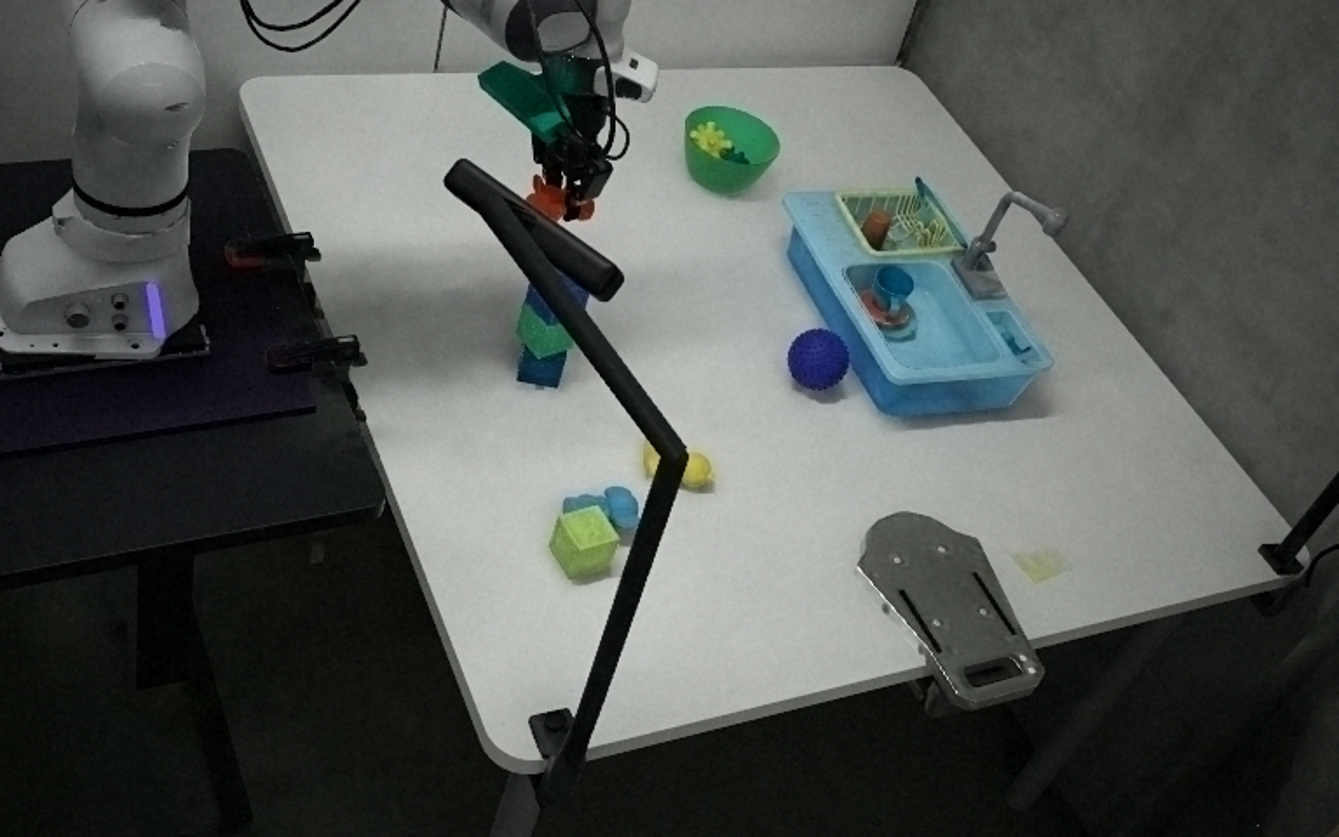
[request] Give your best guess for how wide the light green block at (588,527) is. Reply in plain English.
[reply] The light green block at (588,527) is approximately 0.08 m in width.
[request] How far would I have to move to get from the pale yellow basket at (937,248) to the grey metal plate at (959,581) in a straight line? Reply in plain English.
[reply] The distance of the pale yellow basket at (937,248) from the grey metal plate at (959,581) is about 0.56 m.
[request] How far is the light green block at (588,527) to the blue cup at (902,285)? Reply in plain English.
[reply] The blue cup at (902,285) lies at a distance from the light green block at (588,527) of about 0.67 m.
